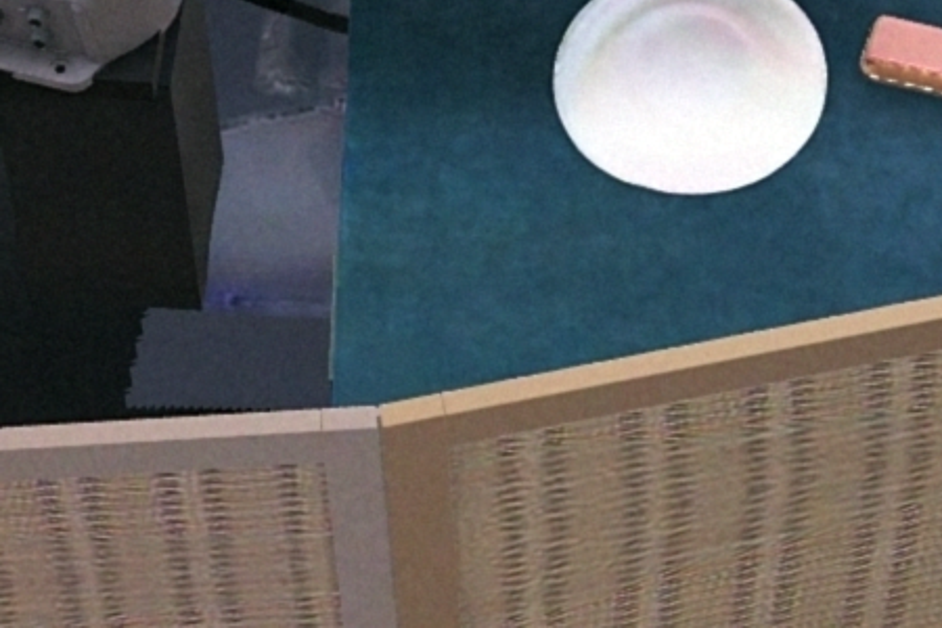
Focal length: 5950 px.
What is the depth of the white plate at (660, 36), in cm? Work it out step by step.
Actual size: about 20.6 cm
Edge pixels: (555, 78), (826, 78)
Size in the image = 826 - 555 = 271 px
Distance from the camera = focal length * actual size / size in the image = 5950 * 20.6 / 271 = 452.3 cm
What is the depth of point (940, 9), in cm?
456.4
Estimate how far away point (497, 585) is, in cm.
349.3
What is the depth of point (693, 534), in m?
3.50
